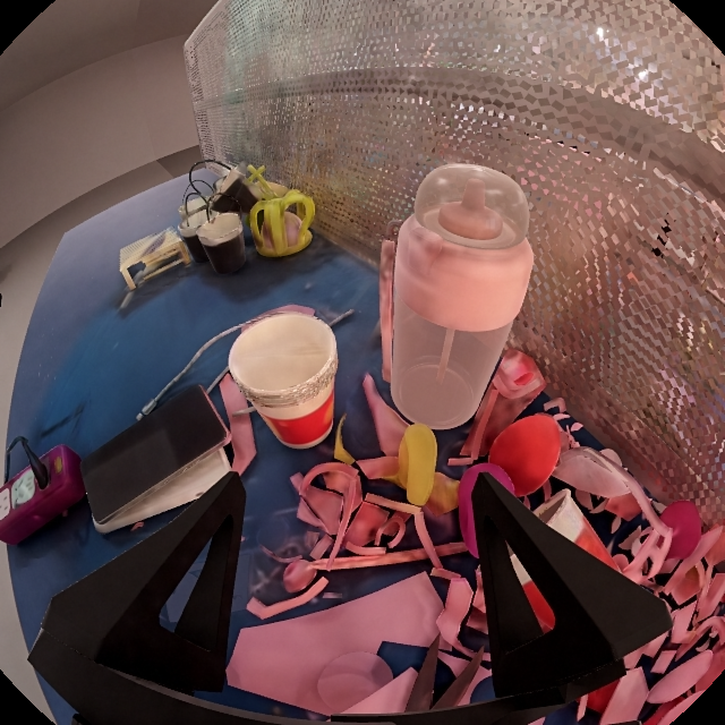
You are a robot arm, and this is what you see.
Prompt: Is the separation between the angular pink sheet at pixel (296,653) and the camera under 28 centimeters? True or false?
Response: true

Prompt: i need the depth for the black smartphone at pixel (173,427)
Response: 25.1 centimeters

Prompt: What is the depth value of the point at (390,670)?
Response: 14.7 centimeters

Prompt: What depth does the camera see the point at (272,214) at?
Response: 41.9 centimeters

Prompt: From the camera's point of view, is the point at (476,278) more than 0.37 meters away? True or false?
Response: false

